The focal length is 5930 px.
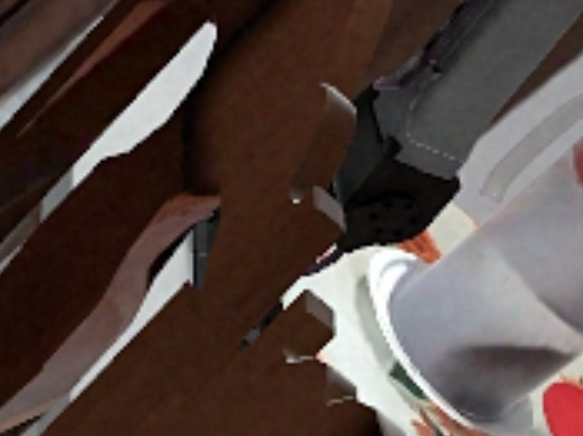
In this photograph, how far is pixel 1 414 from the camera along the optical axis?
354.4 cm

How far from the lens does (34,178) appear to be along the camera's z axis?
12.290 ft

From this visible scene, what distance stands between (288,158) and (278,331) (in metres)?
0.157

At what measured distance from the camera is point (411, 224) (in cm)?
377.1

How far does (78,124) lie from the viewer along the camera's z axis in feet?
12.218

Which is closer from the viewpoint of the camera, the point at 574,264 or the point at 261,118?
the point at 261,118

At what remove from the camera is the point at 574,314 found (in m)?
3.909

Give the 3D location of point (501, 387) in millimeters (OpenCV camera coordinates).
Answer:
(140, 113, 3945)

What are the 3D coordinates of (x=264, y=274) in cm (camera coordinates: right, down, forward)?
(-1.5, 3.2, 333.1)

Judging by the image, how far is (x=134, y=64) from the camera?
370.0 centimetres

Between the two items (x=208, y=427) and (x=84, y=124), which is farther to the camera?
(x=84, y=124)

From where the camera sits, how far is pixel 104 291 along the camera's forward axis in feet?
11.487

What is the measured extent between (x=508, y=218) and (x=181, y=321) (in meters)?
0.615

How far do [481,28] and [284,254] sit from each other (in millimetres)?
419

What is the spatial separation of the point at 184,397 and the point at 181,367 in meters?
0.074

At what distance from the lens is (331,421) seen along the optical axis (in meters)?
3.131

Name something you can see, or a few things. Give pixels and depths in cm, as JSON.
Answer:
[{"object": "flat red plastic lid", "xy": [571, 414], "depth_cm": 371.5}, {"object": "red lidded pitcher", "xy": [544, 311], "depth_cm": 390.8}, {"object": "white saucer", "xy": [398, 264], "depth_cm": 401.0}]
